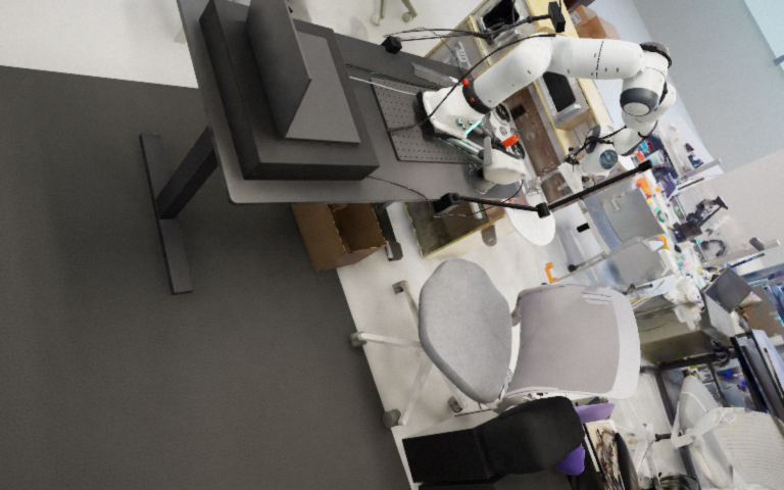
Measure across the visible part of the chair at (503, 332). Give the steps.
Real span ≈ 91.3 cm
Edge pixels: (393, 346), (634, 317)
Span in the image = √((634 - 393)² + (346 - 317)²) = 243 px
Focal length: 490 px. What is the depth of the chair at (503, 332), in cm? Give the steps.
Depth = focal length × real span / span in the image = 490 × 91.3 / 243 = 184.1 cm
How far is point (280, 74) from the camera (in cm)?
108.0
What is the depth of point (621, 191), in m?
2.668
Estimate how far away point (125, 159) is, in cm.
170.2
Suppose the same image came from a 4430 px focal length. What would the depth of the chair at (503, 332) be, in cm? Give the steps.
Depth = focal length × real span / span in the image = 4430 × 91.3 / 243 = 1664.4 cm
